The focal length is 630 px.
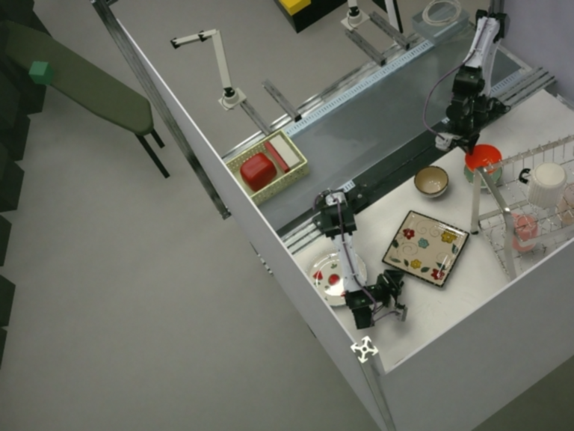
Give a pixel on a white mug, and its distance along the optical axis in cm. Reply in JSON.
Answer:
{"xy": [540, 189], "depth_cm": 162.3}

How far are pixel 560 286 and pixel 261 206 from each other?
1.283 meters

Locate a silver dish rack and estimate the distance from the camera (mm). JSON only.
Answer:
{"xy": [503, 209], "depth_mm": 1622}

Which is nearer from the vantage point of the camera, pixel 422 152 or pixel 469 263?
pixel 469 263

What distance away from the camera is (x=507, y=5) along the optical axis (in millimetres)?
2314

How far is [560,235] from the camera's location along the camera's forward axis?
1.995 meters

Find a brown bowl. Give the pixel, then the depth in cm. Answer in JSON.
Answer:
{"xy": [433, 179], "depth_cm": 217.9}

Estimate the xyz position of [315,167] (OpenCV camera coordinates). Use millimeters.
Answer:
(106, -175, 2331)

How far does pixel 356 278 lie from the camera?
180.2cm

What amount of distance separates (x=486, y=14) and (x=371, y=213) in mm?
738

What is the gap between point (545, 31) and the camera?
2205 mm

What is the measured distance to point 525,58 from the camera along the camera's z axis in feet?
7.901

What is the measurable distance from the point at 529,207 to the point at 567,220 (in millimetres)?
154

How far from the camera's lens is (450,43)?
2.486 metres

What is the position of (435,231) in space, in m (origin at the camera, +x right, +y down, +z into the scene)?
(0.489, 0.053, 2.083)

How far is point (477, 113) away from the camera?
7.250 feet

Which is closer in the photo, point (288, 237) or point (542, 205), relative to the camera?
point (542, 205)

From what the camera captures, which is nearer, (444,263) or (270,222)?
(444,263)

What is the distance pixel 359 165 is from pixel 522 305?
122.7cm

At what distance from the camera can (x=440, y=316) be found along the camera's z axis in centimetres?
195.0

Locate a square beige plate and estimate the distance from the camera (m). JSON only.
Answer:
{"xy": [445, 242], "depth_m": 2.057}
